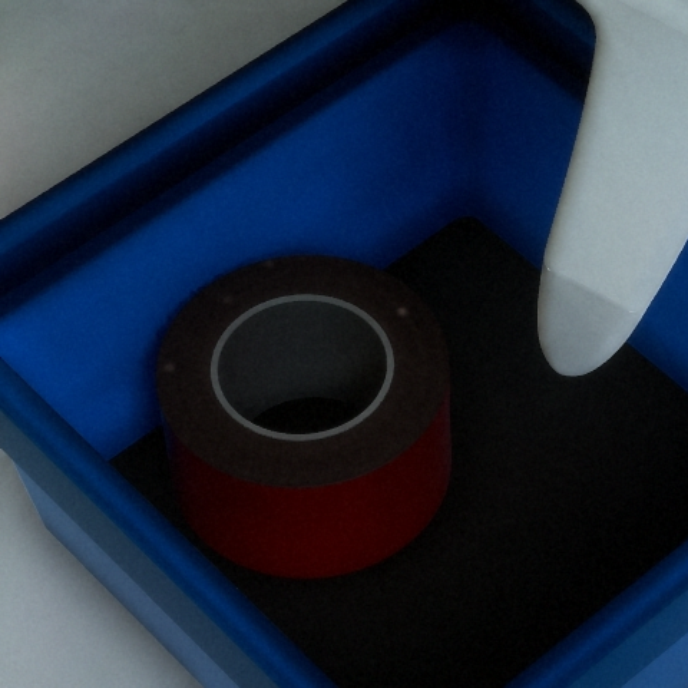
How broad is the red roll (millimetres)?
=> Probably around 43 mm.
